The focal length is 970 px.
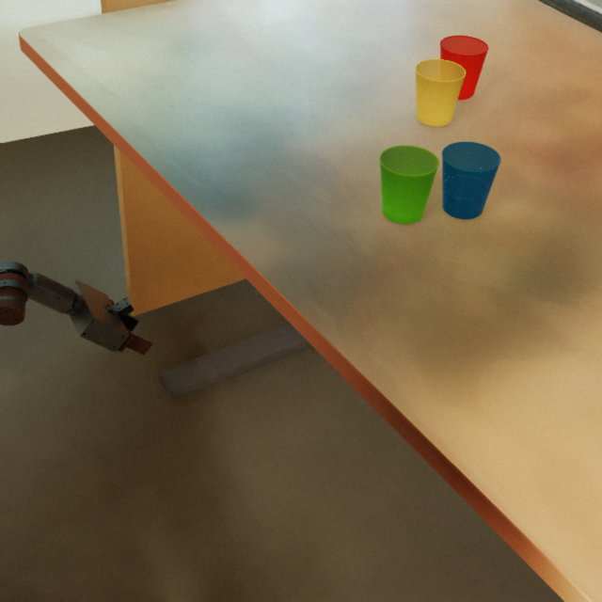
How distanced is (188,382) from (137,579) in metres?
0.467

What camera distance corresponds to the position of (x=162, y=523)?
176.5cm

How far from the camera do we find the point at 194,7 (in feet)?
5.852

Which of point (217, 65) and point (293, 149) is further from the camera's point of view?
point (217, 65)

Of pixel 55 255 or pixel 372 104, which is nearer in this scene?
pixel 372 104

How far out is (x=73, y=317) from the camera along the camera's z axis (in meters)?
1.745

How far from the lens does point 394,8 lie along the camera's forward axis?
1.816 m

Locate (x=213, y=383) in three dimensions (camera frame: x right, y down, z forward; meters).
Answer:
(-0.186, 0.174, 2.045)

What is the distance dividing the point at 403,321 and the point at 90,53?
820mm

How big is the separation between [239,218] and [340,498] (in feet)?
2.523

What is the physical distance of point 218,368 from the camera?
2.051 meters

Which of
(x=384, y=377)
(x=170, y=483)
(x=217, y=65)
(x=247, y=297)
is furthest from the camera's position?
(x=247, y=297)

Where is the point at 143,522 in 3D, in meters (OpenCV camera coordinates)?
(-0.287, 0.404, 1.765)

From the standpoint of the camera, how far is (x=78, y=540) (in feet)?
5.669

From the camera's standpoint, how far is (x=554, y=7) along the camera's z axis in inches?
74.31

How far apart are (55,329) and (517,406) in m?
1.407

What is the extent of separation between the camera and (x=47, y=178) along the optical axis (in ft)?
8.743
